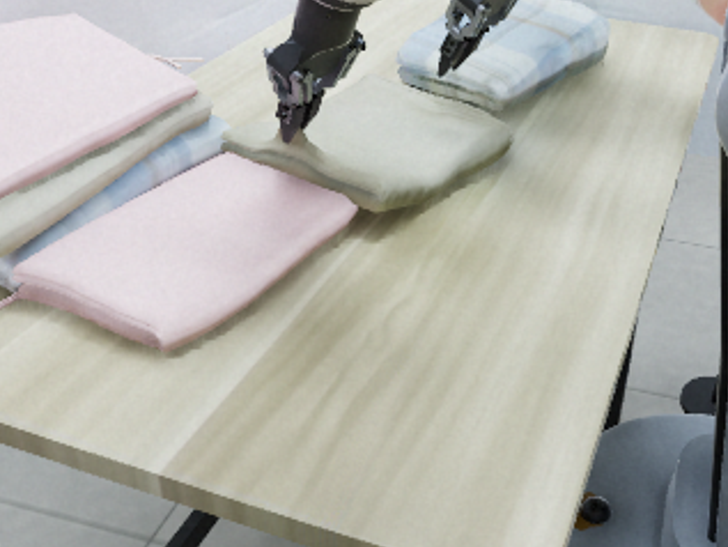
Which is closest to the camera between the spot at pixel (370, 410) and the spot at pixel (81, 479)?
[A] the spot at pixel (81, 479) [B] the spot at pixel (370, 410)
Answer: [B]
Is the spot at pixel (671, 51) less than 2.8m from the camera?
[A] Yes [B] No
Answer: [A]
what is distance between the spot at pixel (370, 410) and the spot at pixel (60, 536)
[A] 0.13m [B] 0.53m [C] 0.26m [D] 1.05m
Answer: [D]
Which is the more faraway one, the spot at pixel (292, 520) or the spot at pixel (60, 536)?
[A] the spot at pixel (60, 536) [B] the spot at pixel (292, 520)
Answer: [A]
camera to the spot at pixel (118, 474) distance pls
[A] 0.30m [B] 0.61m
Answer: [B]
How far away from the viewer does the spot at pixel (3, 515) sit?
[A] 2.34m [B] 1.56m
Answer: [B]
